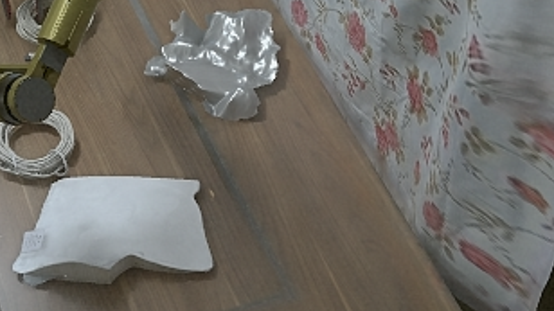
**Give me the depth of the white coiled cable at pixel x=2, y=146. Give it in m.**
About 2.45 metres

**Which has the lower depth value, the surface at x=468, y=119 or the crumpled silver foil at pixel x=227, y=79?**
The surface at x=468, y=119

**depth of the surface at x=490, y=186
Give it in m.**
About 2.10 metres

**What distance is the white towel at pixel x=107, y=229 from the camera at? Give it in m.**
About 2.25 metres

**Report the depth value at the surface at x=40, y=15. Give it in m.**
About 2.66 metres

**How far does the camera sit from the surface at x=241, y=198? Give it in m.**
About 2.38 metres

**Roughly how much farther back than the surface at x=80, y=245 is the surface at x=196, y=17? Give it in m.**
About 0.48 metres

